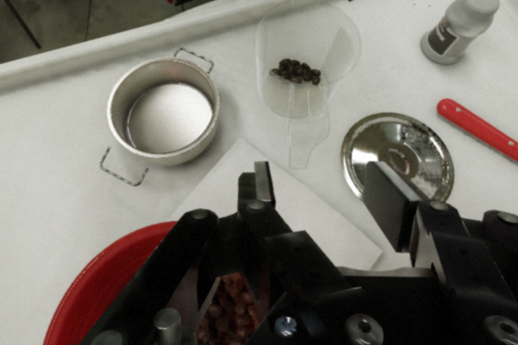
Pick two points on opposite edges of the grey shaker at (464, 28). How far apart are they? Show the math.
True size ≈ 3.6 cm
Edge pixels: (445, 11), (475, 38)
Size in the image = √((475 − 445)² + (38 − 11)²) = 40 px
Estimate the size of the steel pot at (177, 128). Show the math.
True size ≈ 9.5 cm
Edge pixels: (107, 118), (218, 99)
Size in the image = √((218 − 107)² + (118 − 99)²) = 113 px
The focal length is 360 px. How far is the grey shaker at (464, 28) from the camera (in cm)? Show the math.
Depth = focal length × true size ÷ size in the image = 360 × 3.6 ÷ 40 = 32.4 cm
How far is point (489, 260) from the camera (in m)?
0.087
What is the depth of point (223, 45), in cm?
37.8
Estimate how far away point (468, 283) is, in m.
0.080
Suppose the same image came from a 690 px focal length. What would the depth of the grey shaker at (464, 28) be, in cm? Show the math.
Depth = focal length × true size ÷ size in the image = 690 × 3.6 ÷ 40 = 62.1 cm
